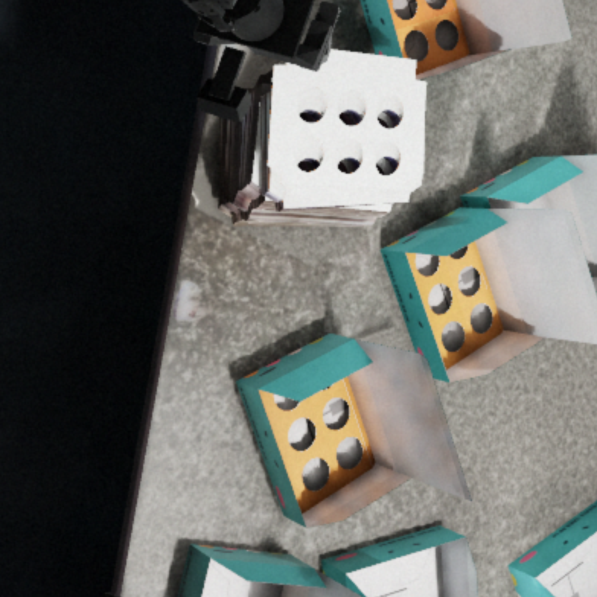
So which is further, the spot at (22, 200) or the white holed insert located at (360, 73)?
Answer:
spot at (22, 200)
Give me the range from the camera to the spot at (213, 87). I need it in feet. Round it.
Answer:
3
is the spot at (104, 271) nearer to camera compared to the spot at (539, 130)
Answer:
No.
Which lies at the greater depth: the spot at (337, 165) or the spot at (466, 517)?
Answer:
spot at (466, 517)
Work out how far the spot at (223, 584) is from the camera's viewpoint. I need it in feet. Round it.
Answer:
5
